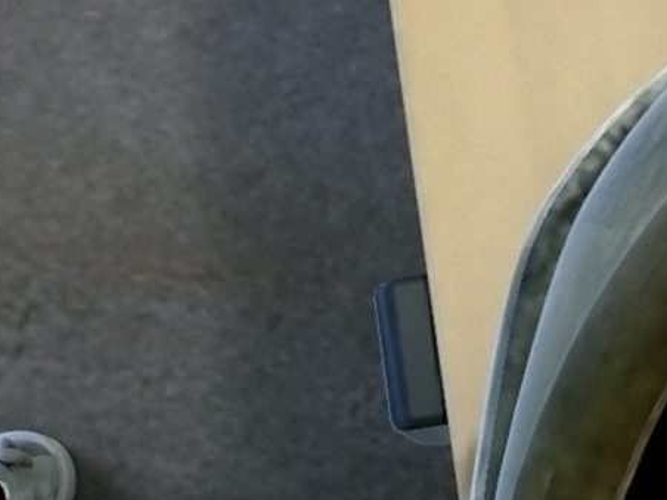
* **pixel (167, 381) distance from viewpoint:** 115.2 cm
* **pixel (602, 460) distance from viewpoint:** 12.8 cm
* **pixel (596, 356) distance from viewpoint:** 12.6 cm
* **pixel (356, 326) distance from viewpoint:** 114.8 cm
* **pixel (611, 292) distance from viewpoint:** 12.6 cm
* **pixel (121, 40) distance from viewpoint:** 119.9 cm
* **distance camera to pixel (486, 425):** 18.5 cm
* **pixel (602, 460) → pixel (611, 292) length:** 1.3 cm
